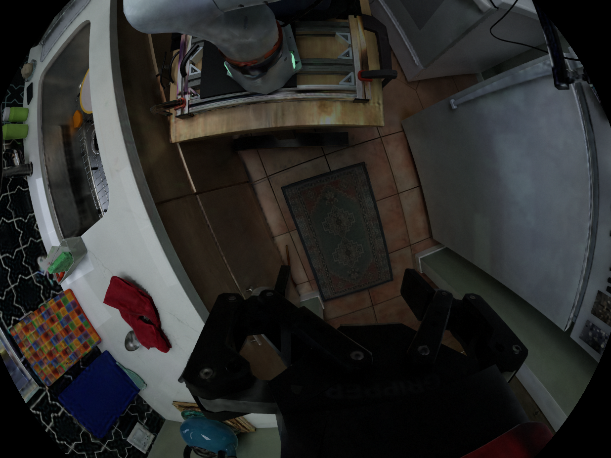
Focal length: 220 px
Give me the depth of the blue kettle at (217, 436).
Roughly 0.443 meters from the viewpoint.
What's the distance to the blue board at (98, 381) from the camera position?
It's about 0.426 meters away.
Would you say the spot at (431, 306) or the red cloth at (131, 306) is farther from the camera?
The red cloth at (131, 306) is further away.
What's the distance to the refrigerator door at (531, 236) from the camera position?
Approximately 0.443 meters.
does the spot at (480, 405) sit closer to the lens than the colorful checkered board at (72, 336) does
Yes.
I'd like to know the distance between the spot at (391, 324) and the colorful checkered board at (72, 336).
roughly 0.964 meters
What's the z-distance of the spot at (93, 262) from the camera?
0.424 meters.
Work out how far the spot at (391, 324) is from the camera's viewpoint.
About 0.092 meters.
